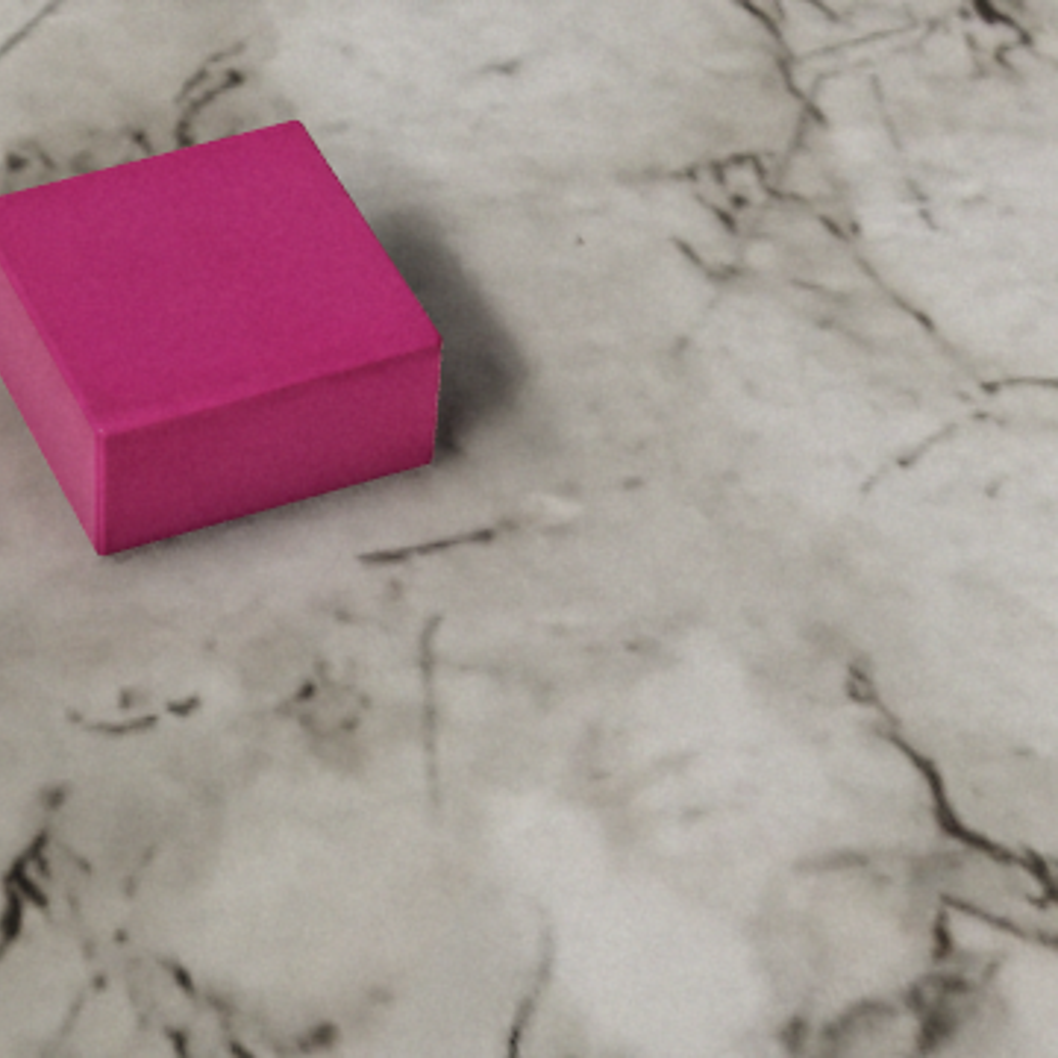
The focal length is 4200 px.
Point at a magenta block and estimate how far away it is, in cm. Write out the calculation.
Position in the image: (121, 333)
Edges: (8, 388), (402, 276)
Apparent size = sqrt((402 - 8)^2 + (388 - 276)^2) = 410 px
Physical size ≈ 3.4 cm
Distance = focal length * physical size / apparent size = 4200 * 3.4 / 410 = 34.8 cm
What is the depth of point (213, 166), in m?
0.35
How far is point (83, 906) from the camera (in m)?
0.32
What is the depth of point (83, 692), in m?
0.33
